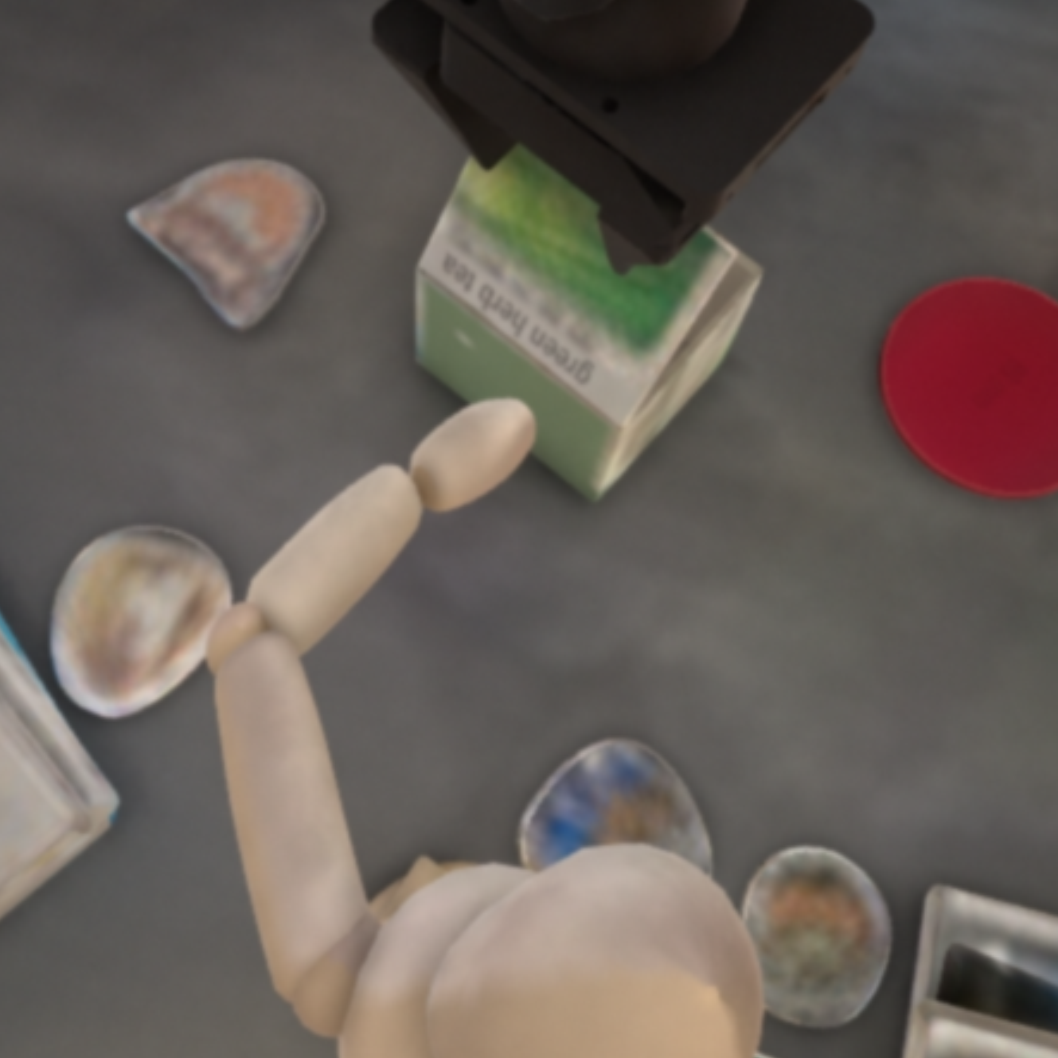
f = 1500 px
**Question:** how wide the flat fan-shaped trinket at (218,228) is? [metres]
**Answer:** 0.058 m

